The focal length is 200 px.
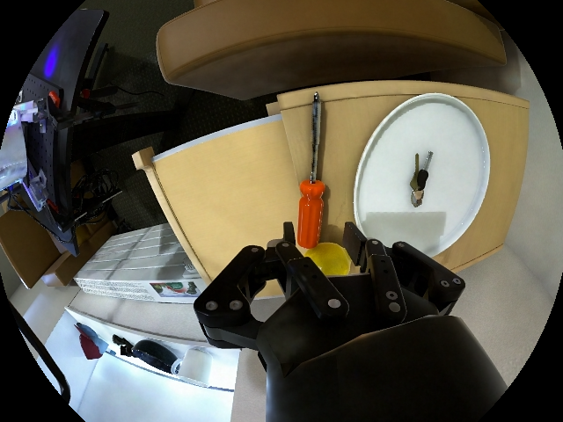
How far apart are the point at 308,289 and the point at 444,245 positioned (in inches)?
13.45

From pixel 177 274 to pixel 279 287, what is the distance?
0.361 m

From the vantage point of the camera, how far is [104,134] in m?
0.363

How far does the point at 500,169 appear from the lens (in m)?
0.205

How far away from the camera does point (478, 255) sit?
305 mm

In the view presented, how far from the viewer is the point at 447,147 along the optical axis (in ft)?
0.652

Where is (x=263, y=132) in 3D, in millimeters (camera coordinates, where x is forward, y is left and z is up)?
(249, 24, 104)

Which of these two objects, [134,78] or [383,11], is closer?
[383,11]

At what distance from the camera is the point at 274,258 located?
11.5 cm

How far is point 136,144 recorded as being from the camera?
0.894 metres

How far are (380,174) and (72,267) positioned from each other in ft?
4.720

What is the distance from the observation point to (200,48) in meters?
0.186

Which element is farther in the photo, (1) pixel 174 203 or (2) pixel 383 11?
(1) pixel 174 203

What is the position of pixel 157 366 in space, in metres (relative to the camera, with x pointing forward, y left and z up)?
(0.464, 0.455, -0.568)

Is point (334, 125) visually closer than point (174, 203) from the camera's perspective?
Yes

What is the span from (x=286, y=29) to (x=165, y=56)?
0.171 metres

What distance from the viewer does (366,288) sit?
82mm

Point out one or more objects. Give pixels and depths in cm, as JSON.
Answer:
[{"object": "orange screwdriver", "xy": [308, 237], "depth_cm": 24.7}, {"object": "cap", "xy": [102, 346], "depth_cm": 60.8}, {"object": "bowl", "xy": [147, 347], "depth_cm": 40.0}, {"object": "keys", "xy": [417, 185], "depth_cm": 22.3}, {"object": "white mug", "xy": [194, 368], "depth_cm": 36.0}]
